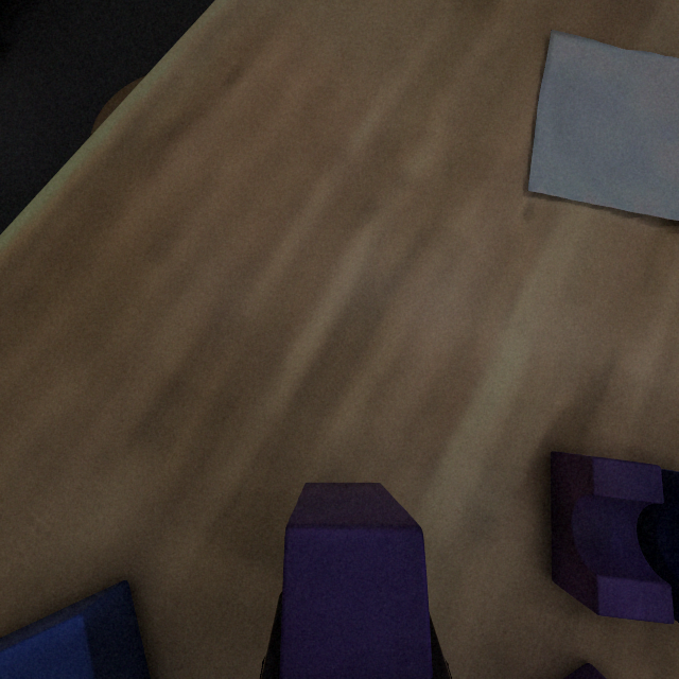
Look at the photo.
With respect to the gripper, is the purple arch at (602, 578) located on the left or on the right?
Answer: right
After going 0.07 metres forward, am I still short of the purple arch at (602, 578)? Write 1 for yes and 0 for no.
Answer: 0
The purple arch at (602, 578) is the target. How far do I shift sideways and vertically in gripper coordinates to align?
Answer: 0.130 metres to the right; 0.036 metres down
